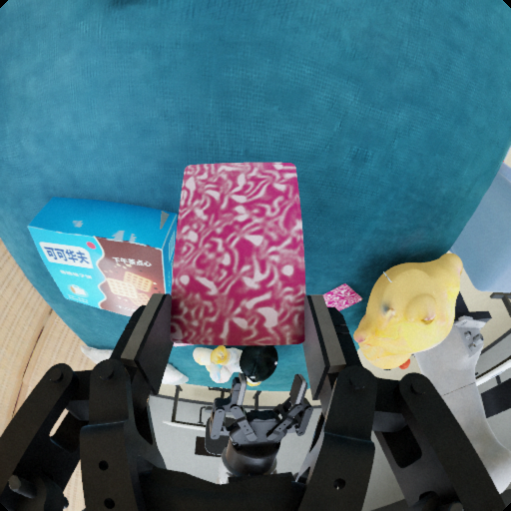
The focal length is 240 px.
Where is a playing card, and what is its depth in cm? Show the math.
Position in the image: (247, 211)
Opposite edges: (174, 254), (304, 254)
Span in pixels = 304 - 174 = 130 px
True span ≈ 5.7 cm
Distance from the camera = focal length · true span / span in pixels = 240 · 5.7 / 130 = 10.5 cm
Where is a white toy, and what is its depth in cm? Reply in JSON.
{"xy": [219, 365], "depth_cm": 41.6}
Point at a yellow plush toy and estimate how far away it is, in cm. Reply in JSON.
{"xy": [399, 311], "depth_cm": 20.8}
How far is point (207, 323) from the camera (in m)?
0.10
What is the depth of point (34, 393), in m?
0.04
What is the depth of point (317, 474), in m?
0.03
